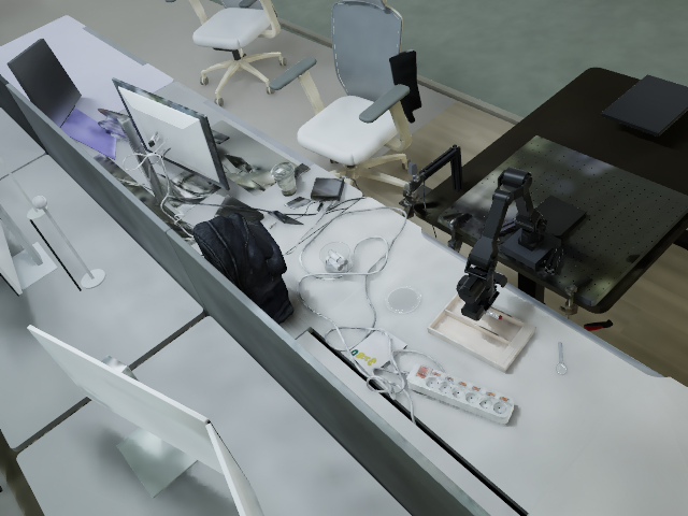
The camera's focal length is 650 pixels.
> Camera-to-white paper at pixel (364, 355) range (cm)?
The depth is 206 centimeters.
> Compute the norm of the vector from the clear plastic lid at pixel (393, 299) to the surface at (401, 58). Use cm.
Around 150 centimeters.
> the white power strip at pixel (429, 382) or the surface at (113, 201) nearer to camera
The white power strip at pixel (429, 382) is the nearer one.
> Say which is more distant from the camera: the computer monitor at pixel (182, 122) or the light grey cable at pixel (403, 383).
The computer monitor is more distant.
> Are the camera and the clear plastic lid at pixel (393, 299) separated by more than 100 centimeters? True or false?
True.
